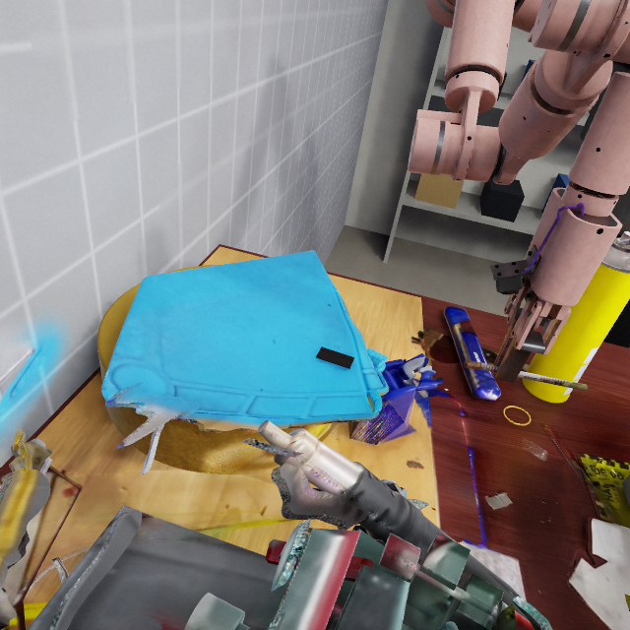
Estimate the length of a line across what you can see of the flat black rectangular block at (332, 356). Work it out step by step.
Physical size: about 3.8 cm
Endpoints: (318, 352), (352, 363)
Size in pixels = sqrt((352 - 318)^2 + (363 - 352)^2) = 36 px
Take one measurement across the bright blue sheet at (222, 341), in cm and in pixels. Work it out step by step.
Physical size: about 27.3 cm
Endpoints: (113, 351), (359, 330)
Size in pixels = sqrt((359 - 113)^2 + (351 - 330)^2) = 247 px
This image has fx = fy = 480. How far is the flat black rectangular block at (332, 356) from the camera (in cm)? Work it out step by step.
Distance from the camera = focal length * physical size / size in pixels = 480 * 3.8 / 36 = 50.7 cm
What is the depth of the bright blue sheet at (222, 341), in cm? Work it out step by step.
Distance from the camera = focal length * physical size / size in pixels = 480 * 27.3 / 247 = 53.1 cm
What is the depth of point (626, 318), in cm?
90.9
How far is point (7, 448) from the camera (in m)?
0.467
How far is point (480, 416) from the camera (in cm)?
61.7
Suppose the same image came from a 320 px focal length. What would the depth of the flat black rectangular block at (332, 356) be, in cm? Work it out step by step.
Distance from the camera = focal length * physical size / size in pixels = 320 * 3.8 / 36 = 33.8 cm
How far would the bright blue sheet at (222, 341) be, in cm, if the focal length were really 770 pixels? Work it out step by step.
Distance from the camera = focal length * physical size / size in pixels = 770 * 27.3 / 247 = 85.1 cm
